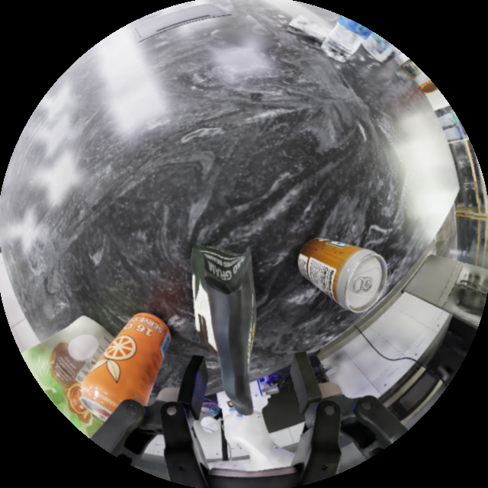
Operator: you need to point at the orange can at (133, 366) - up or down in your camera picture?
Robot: Down
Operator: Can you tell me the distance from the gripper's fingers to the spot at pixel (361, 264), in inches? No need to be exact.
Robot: 4 inches
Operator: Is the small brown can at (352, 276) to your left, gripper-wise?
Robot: No
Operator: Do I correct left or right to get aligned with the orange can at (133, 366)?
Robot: Left
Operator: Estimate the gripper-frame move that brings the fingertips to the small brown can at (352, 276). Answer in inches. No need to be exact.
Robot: Right: 3 inches, up: 2 inches and forward: 1 inch
